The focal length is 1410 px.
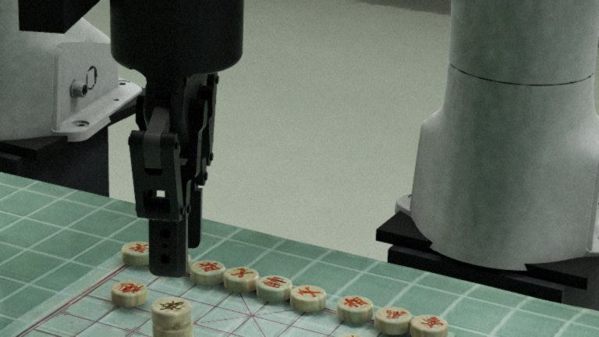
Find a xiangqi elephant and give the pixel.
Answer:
(349, 313)

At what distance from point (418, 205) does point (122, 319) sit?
273mm

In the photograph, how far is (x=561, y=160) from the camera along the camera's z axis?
1042 millimetres

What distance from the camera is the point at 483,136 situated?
1040 millimetres

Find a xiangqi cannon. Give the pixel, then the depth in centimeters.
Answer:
[136, 289], 97.8 centimeters

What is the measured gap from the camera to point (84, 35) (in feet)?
4.338

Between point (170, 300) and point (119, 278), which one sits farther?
point (119, 278)

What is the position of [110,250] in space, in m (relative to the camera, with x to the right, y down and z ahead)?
(-0.143, 0.062, 1.067)

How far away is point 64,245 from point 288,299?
19.0 cm

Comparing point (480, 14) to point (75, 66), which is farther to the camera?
point (75, 66)

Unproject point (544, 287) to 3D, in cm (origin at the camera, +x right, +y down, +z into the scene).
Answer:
(18.0, 8.8, 103.9)

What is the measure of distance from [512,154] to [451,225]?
0.074 meters

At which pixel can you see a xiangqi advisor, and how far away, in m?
(299, 295), 0.978 m

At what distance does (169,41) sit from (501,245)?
15.13 inches

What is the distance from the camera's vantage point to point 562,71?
1019 mm

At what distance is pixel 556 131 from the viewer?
1.034 meters

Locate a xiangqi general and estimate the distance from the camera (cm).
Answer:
[272, 291], 98.5 cm

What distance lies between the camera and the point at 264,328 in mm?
954

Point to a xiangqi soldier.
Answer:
[171, 314]

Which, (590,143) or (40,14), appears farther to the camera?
(590,143)

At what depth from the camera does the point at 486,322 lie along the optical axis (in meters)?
0.976

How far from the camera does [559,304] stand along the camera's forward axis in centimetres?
100.6

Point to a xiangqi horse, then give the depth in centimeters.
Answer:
[386,325], 94.6 centimeters
